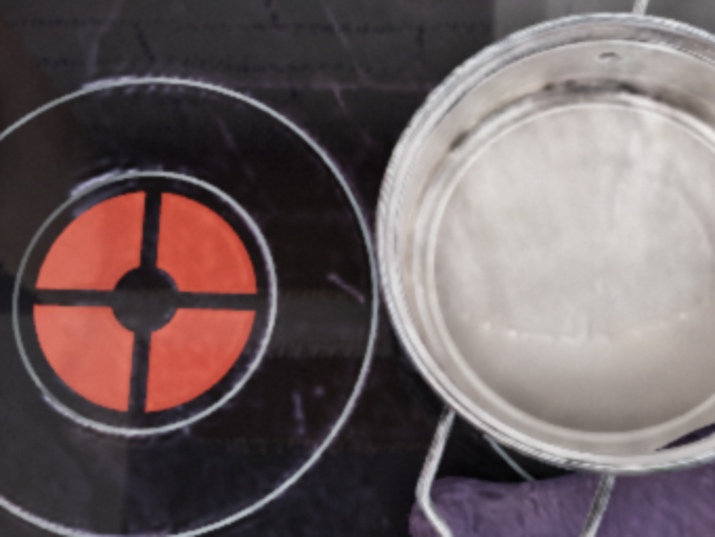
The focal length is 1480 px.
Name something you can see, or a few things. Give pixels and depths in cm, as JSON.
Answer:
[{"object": "silver metal pot", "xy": [554, 168], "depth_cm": 34.0}]

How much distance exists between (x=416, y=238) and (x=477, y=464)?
52mm

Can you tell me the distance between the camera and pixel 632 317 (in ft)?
1.084

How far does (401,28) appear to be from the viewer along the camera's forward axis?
13.86 inches

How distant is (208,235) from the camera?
34.2 cm

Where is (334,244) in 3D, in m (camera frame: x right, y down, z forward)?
(-0.005, -0.006, 0.340)

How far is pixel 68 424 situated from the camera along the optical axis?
0.334 metres

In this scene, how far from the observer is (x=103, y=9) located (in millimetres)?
358

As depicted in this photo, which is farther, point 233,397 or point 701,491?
point 233,397

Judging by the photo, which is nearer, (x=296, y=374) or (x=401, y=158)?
(x=401, y=158)

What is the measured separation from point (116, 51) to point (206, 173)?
0.125ft

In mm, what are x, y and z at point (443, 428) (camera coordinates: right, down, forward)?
(17, 33, 302)

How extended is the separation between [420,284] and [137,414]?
69 mm

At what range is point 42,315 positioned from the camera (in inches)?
13.38

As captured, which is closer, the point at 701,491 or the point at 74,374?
the point at 701,491

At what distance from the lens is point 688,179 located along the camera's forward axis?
13.28 inches

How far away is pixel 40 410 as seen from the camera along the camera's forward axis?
335 millimetres

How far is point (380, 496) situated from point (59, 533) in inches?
2.77
